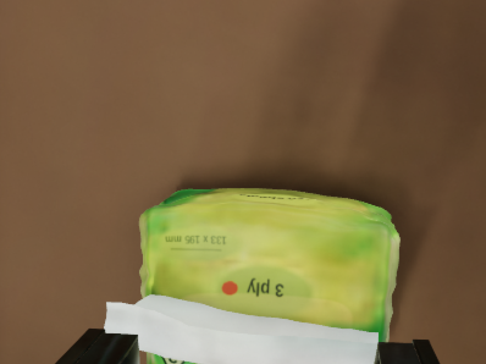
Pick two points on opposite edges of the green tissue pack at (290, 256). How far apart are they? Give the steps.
Physical size ≈ 13.6 cm
Opposite edges: (139, 228), (395, 276)
Size in the image = √((395 − 139)² + (276 − 228)²) = 260 px
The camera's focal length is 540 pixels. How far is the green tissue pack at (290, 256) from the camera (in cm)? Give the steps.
Depth = focal length × physical size / size in the image = 540 × 13.6 / 260 = 28.2 cm
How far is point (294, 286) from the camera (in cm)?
27.8
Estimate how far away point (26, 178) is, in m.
0.335
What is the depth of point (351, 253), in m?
0.276
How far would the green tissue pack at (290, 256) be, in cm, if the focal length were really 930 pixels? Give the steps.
Depth = focal length × physical size / size in the image = 930 × 13.6 / 260 = 48.6 cm
